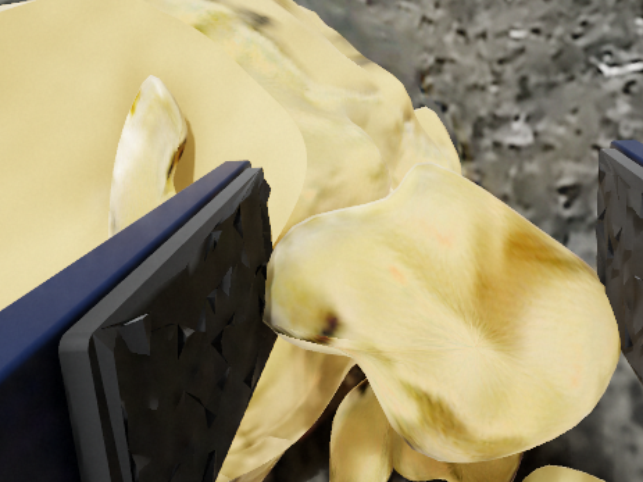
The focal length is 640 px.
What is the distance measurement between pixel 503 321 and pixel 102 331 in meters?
0.048

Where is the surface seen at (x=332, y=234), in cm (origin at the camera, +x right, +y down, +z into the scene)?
(0.2, -0.1, 9.1)

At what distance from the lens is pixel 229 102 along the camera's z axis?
14.1 centimetres

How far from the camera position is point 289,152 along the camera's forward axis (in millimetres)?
134

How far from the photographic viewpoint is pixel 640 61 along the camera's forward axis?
19.6cm

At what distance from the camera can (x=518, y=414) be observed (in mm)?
74

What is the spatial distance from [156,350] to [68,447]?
10 millimetres

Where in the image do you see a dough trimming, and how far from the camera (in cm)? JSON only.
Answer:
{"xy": [352, 449], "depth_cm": 15.9}

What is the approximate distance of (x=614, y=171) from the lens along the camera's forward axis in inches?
3.03

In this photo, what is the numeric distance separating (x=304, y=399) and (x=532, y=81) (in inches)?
5.14

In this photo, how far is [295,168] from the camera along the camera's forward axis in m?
0.134

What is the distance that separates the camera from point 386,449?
157 millimetres

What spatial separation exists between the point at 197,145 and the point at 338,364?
5.7cm

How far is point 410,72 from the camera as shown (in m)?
0.218

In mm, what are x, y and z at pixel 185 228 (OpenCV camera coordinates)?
(-13, -2, 68)
